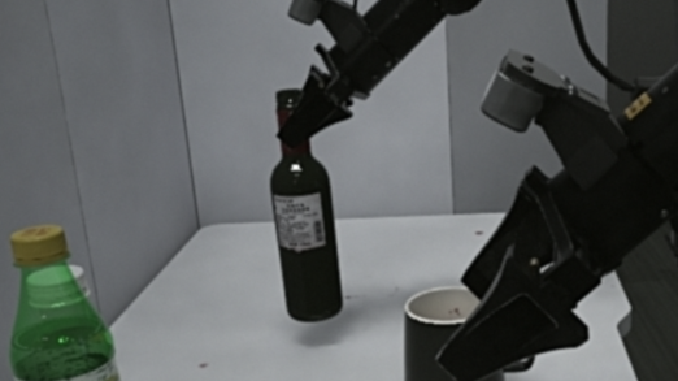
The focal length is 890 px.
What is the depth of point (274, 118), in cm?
134.3
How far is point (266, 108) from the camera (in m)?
1.34
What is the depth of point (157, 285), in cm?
114.3
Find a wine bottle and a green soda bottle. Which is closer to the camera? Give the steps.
Wine bottle: at (305, 250), depth ≈ 90.2 cm
Green soda bottle: at (47, 320), depth ≈ 53.6 cm
Compare the depths: 53.6 < 90.2
Closer to the camera: green soda bottle
